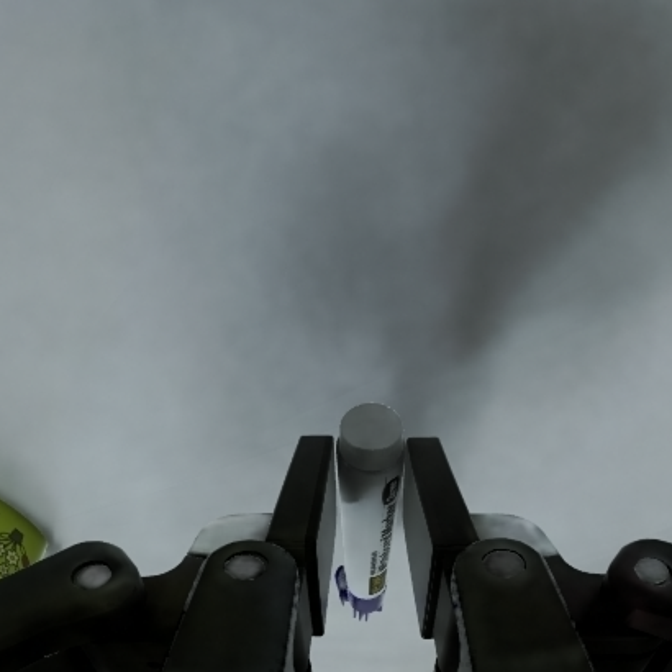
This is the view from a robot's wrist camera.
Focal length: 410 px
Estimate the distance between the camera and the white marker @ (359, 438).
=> 76mm
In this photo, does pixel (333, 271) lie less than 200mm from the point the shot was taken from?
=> Yes
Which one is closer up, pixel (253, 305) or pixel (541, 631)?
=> Pixel (541, 631)
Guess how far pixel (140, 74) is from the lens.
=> 88mm
